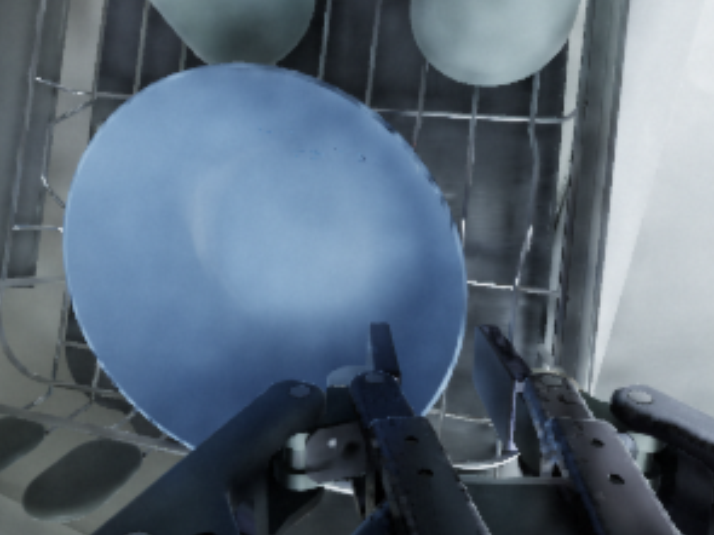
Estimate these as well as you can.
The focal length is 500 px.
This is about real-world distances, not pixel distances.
How far is pixel <240, 286> located from pixel <693, 507>? Answer: 21 centimeters
how far apart pixel <30, 15> and pixel <199, 449> Answer: 31 centimeters
closer one? pixel <698, 468> / pixel <342, 83> Answer: pixel <698, 468>
